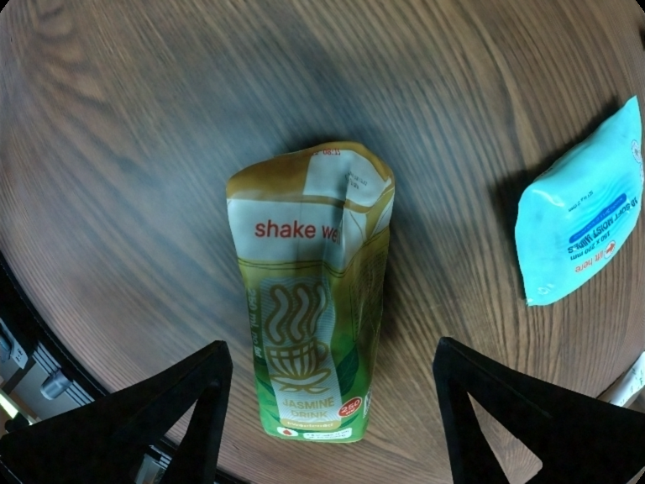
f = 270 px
Given the spot at pixel (469, 275) and the spot at pixel (270, 123), return the one farther from the camera.
Answer: Between the spot at pixel (469, 275) and the spot at pixel (270, 123), the object deeper in the scene is the spot at pixel (469, 275).
Which is nearer in depth, the yellow green drink carton at (333, 300) or the spot at pixel (154, 366)?
Answer: Between the spot at pixel (154, 366) and the yellow green drink carton at (333, 300), the nearer to the camera turns out to be the yellow green drink carton at (333, 300).
How far away from the viewer does the light blue packet at (598, 209) sit? Give it in cm. Roughly is fine.
Answer: In this image, the depth of the light blue packet at (598, 209) is roughly 8cm.
Tell me how far into the scene the spot at pixel (404, 366) sits, measured from the camera. Give it in cm. Roughly is fine.
Answer: The spot at pixel (404, 366) is at a depth of 15cm.
